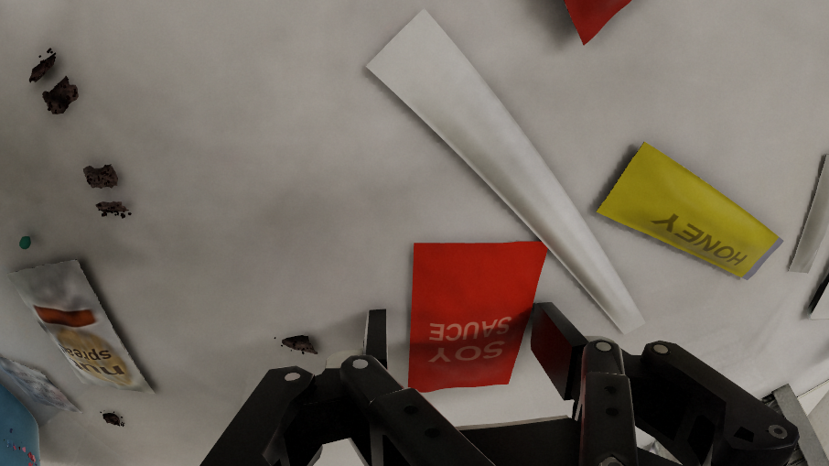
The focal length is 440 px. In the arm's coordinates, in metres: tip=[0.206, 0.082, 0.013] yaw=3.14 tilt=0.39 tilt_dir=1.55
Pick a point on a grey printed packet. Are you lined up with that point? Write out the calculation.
Grey printed packet: pixel (31, 382)
Spot straight below the gripper: (449, 270)
Gap right in the picture ≈ -0.254 m
Gap up in the picture ≈ -0.063 m
Picture right, in the arm's axes = (cos(yaw), sin(yaw)) = (cos(3.14), sin(3.14)) = (-1.000, 0.002)
Picture up, in the arm's axes = (-sin(yaw), cos(yaw)) = (-0.002, -1.000)
Move = gap right * picture right + gap up * picture up = -0.254 * (-1.000, 0.002) + (-0.063) * (-0.002, -1.000) = (0.254, 0.062) m
Goal = tip + move = (0.206, 0.082) + (0.254, 0.062) = (0.460, 0.144) m
Length of the move = sqrt(0.254^2 + 0.062^2) = 0.261 m
Lined up (within 0.02 m)? 0.261 >= 0.02, so no
